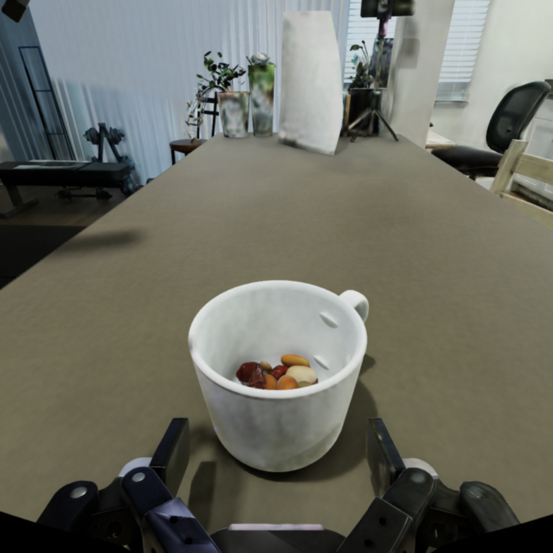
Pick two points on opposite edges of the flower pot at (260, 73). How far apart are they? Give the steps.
Actual size ≈ 7.6 cm
Edge pixels: (250, 95), (273, 93)
Apparent size = √((273 - 250)² + (95 - 93)²) = 23 px
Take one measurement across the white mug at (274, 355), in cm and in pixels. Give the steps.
Actual size ≈ 10.4 cm
Edge pixels: (257, 469), (286, 280)
Apparent size = √((286 - 257)² + (469 - 280)²) = 191 px
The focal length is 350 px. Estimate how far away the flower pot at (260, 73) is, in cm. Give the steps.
Distance from the camera = focal length · actual size / apparent size = 350 · 7.6 / 23 = 115.7 cm
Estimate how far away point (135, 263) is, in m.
0.394
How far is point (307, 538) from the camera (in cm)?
10.3
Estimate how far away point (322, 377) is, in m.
0.224
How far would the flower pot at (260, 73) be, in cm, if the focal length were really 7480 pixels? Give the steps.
Distance from the camera = focal length · actual size / apparent size = 7480 · 7.6 / 23 = 2471.7 cm
